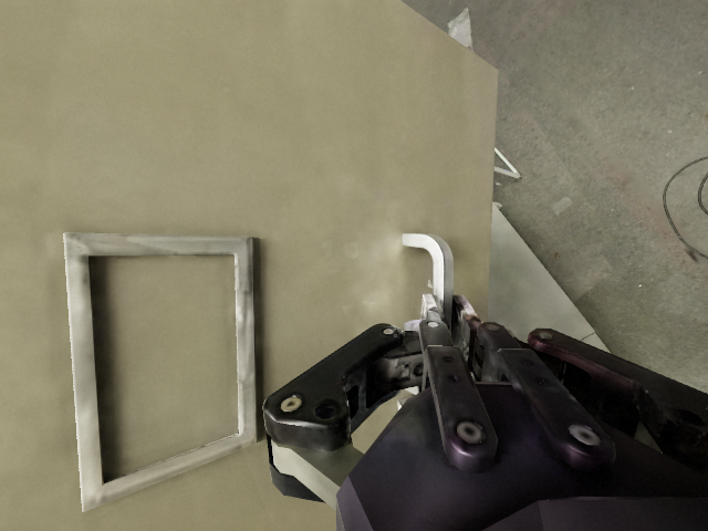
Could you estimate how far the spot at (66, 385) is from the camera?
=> That's 10.0cm.
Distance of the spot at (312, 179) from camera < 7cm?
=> no
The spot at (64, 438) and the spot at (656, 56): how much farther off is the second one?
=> 72.2cm, approximately.
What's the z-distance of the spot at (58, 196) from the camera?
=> I'd estimate 9.6cm.
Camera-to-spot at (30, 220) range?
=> Looks like 9.3cm.
